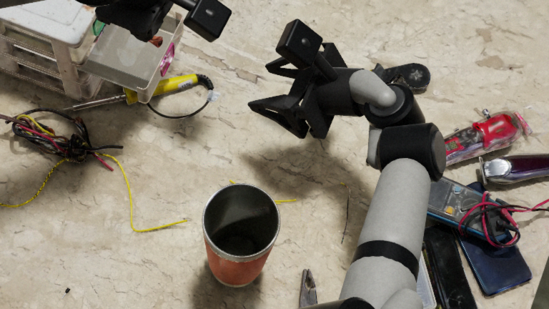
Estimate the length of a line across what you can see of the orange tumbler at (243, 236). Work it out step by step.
Real size ≈ 8.5 cm
Edge pixels: (202, 217), (271, 250)
Size in the image = √((271 − 202)² + (250 − 217)²) = 76 px
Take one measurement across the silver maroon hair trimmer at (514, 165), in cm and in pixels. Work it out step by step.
Real size ≈ 3.8 cm
Edge pixels: (513, 153), (516, 182)
Size in the image = √((516 − 513)² + (182 − 153)²) = 29 px
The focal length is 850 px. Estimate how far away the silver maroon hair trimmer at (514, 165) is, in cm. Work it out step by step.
Distance = focal length × real size / size in the image = 850 × 3.8 / 29 = 111.4 cm
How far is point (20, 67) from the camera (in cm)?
117.0
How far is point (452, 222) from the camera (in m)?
1.099
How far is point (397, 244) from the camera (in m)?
0.794
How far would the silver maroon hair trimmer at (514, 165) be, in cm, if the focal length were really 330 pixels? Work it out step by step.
Distance = focal length × real size / size in the image = 330 × 3.8 / 29 = 43.2 cm
